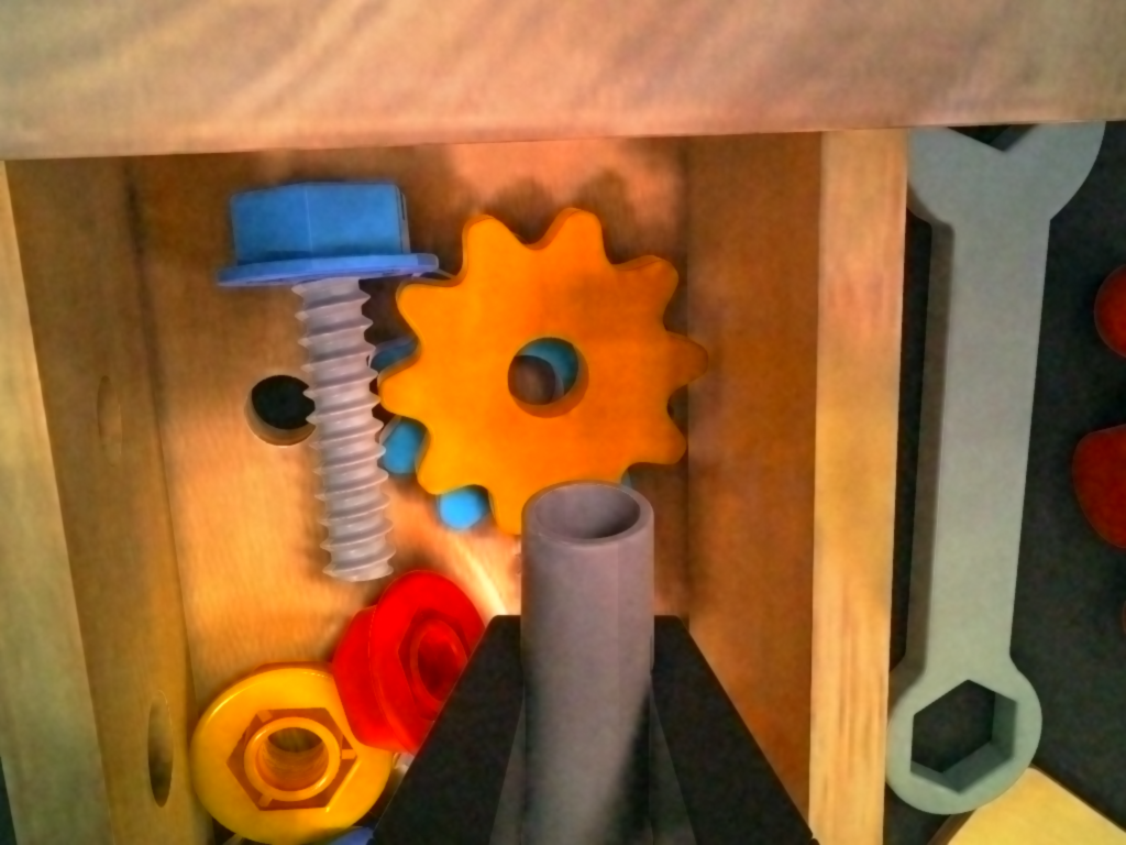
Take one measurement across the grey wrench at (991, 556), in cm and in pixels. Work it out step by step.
Physical size ≈ 14.4 cm
Opposite edges: (982, 806), (1007, 127)
Size in pixels = √((1007 - 982)² + (806 - 127)²) = 679 px
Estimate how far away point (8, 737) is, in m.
0.13
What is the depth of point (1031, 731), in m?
0.23
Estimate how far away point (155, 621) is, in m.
0.17
